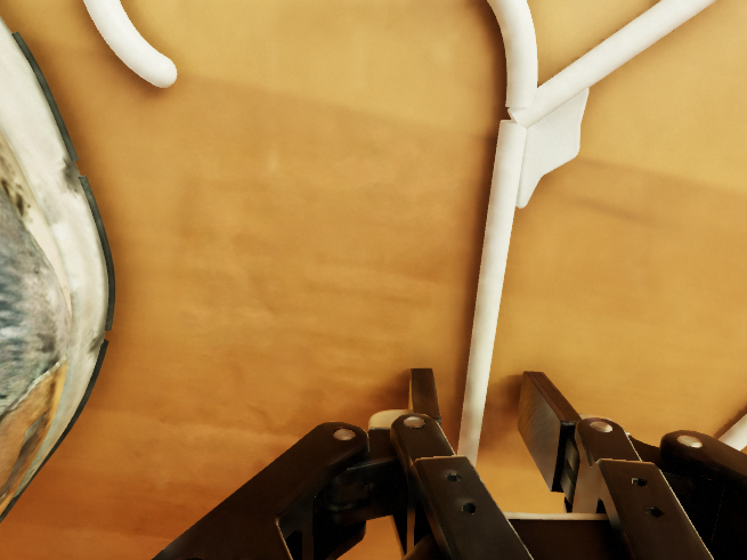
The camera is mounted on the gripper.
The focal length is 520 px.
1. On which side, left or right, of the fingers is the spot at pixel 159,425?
left
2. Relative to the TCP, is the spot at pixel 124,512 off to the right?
nope
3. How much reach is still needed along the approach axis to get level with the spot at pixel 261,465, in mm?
10 mm
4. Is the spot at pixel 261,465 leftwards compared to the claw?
yep
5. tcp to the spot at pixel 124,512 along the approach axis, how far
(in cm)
1.6 cm
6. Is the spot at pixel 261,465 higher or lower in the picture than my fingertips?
lower
